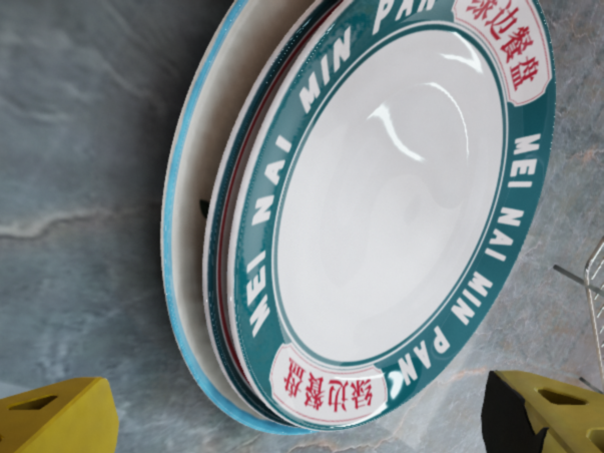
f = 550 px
> In this image, is the metal wire dish rack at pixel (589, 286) less than 34 inches from the tips of the fingers? Answer yes or no.
yes
> Break down the path from the hand to the spot at pixel (133, 29) into its three gripper-frame parts. Answer in inches. Write numbers in words.
left: two inches, up: two inches, forward: three inches
> To center the spot at pixel (516, 44) on the gripper's axis, what sideways and vertical motion is required (inches)? Write numbers in words.
right: three inches, up: one inch
> What forward advance puts the fingertips level with the green rimmed white plate at (397, 219) (inches)? Write numbers in words.
five inches
> What advance is still needed to bring the fingertips level with the spot at pixel (516, 44) (inches)? Write numbers in words.
six inches
> You're trying to reach the green rimmed white plate at (397, 219). Move left or right?
right
